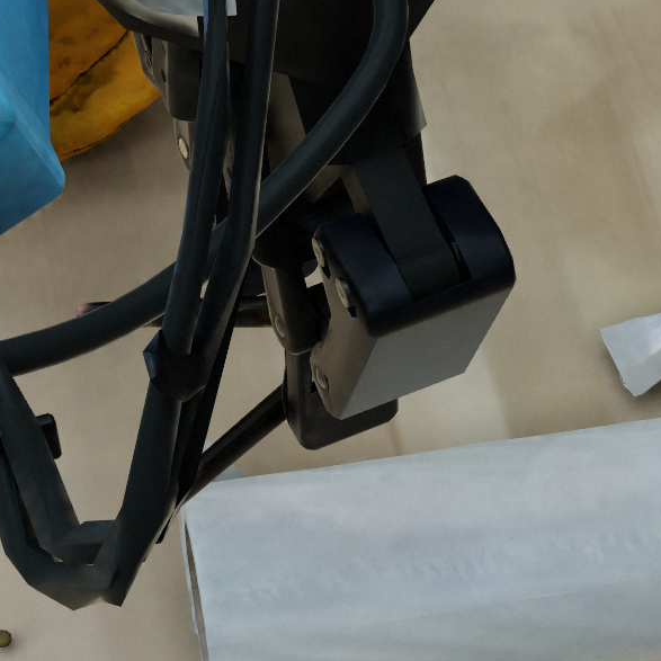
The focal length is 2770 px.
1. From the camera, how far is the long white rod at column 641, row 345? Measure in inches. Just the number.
26.9
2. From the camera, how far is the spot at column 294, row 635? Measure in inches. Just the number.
23.3
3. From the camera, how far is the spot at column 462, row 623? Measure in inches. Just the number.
23.5
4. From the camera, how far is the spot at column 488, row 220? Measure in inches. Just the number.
18.0
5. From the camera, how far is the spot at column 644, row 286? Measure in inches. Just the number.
27.8
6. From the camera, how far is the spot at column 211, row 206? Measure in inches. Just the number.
11.0
